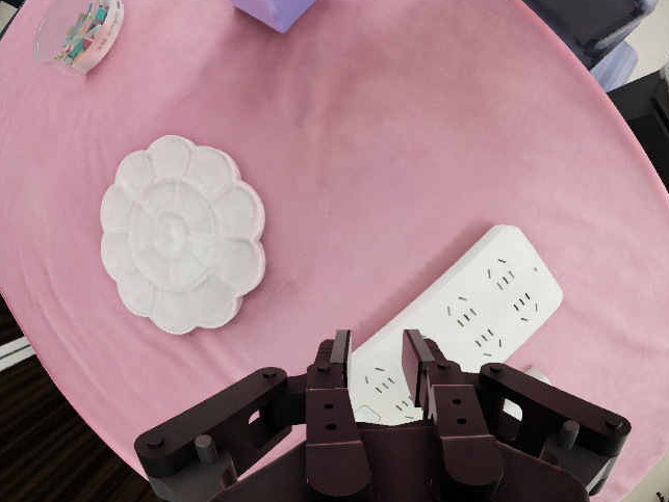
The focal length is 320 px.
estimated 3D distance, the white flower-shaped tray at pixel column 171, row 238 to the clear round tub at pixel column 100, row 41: 24.0 cm.
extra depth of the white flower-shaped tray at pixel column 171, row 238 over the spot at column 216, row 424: 18.2 cm.
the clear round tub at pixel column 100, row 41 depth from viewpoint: 22.7 cm.
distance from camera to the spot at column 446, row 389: 8.2 cm.
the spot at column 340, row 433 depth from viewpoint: 6.6 cm.
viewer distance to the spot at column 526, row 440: 7.6 cm.
